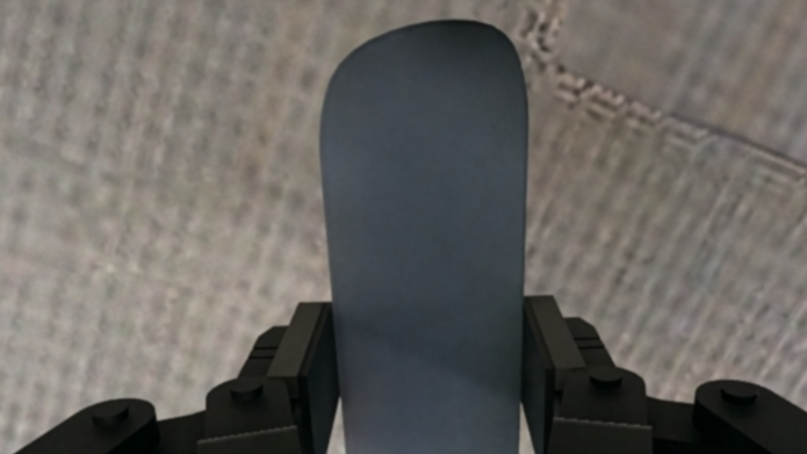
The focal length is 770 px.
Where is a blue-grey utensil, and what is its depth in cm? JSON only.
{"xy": [402, 312], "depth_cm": 15.0}
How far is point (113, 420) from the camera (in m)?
0.108
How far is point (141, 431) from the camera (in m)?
0.107
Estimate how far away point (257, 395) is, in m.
0.115
